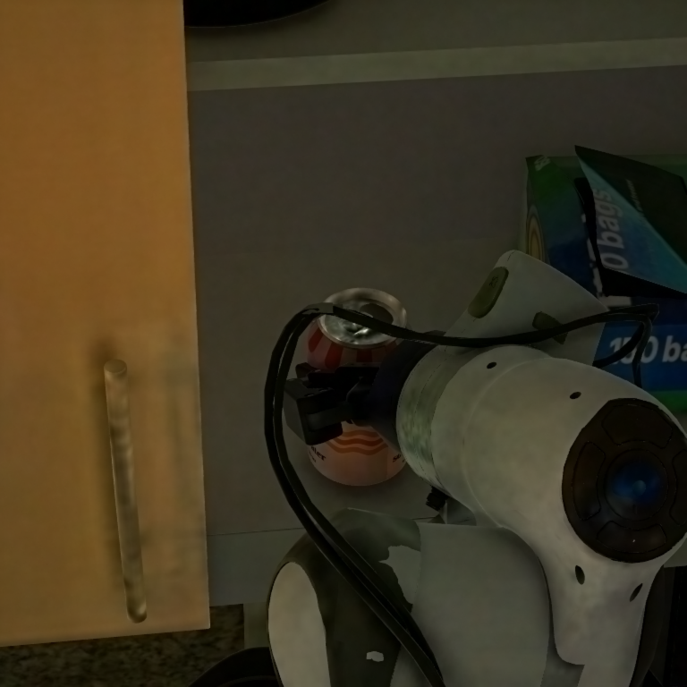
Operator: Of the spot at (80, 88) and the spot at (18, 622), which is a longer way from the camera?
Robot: The spot at (18, 622)
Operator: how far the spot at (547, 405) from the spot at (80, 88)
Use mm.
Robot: 268mm
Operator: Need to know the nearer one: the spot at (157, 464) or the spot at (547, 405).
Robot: The spot at (547, 405)
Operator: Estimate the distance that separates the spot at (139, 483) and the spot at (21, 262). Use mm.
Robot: 178mm
